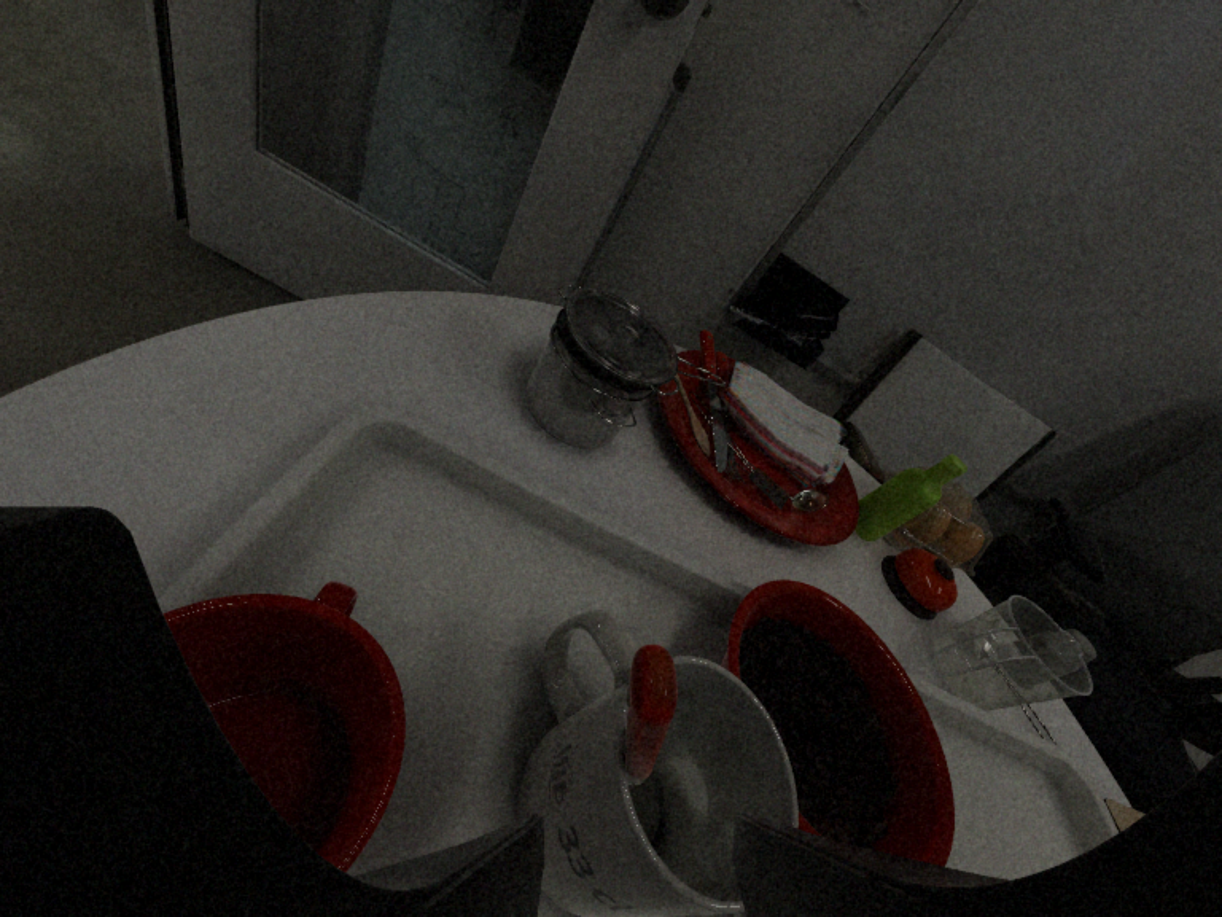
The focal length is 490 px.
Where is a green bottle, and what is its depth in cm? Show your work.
Position in the image: (910, 500)
Edge pixels: (895, 475), (920, 514)
Apparent span = sqrt((920 - 895)**2 + (514 - 475)**2) = 46 px
Real span ~ 4.5 cm
Distance from the camera = focal length * real span / apparent span = 490 * 4.5 / 46 = 47.9 cm
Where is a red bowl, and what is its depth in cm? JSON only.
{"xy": [813, 608], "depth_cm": 34.7}
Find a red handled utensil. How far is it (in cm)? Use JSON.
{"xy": [643, 717], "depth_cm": 11.1}
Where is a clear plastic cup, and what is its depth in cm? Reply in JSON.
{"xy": [987, 651], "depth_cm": 39.1}
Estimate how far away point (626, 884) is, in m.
0.17
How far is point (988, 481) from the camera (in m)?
1.26
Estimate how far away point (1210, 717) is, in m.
1.15
